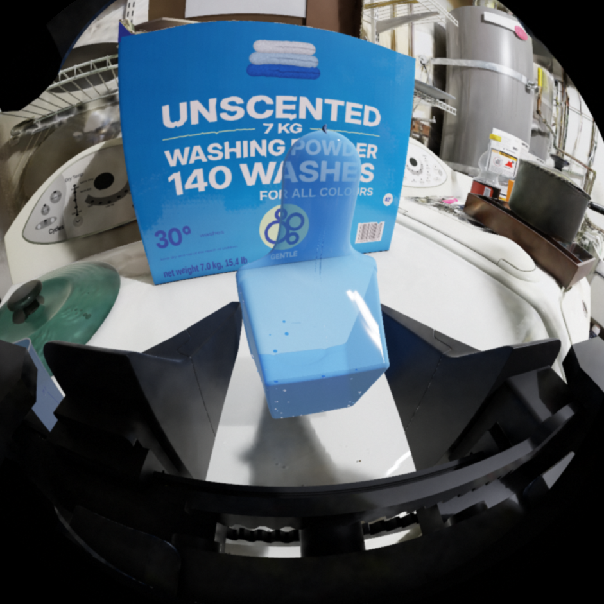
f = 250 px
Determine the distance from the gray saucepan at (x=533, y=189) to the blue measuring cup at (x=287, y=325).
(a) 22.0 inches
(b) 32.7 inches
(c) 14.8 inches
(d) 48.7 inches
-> a
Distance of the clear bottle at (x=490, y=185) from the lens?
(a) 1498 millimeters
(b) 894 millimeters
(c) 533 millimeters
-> c
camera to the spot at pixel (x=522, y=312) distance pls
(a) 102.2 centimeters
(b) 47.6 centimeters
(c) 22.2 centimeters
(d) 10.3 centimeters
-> c
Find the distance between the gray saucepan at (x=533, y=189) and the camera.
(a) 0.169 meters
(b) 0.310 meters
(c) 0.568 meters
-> b
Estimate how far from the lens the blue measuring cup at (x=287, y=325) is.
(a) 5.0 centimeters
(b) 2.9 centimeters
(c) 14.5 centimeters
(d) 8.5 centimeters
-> d
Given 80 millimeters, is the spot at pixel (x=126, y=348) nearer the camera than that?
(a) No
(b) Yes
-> a
